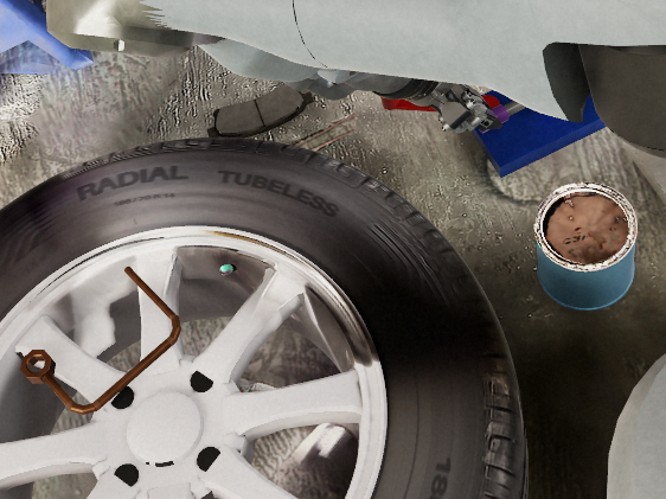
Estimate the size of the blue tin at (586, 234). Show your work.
Physical size ≈ 13.1 cm
Endpoints: (586, 181), (586, 310)
Size in the image = 310 − 181 = 129 px
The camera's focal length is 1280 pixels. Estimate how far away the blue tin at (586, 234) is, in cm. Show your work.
Distance from the camera = focal length × physical size / size in the image = 1280 × 13.1 / 129 = 130.0 cm
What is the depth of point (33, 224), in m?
1.22
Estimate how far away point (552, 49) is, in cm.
56.7
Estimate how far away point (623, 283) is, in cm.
127.8
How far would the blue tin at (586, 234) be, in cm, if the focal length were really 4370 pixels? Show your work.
Distance from the camera = focal length × physical size / size in the image = 4370 × 13.1 / 129 = 443.8 cm
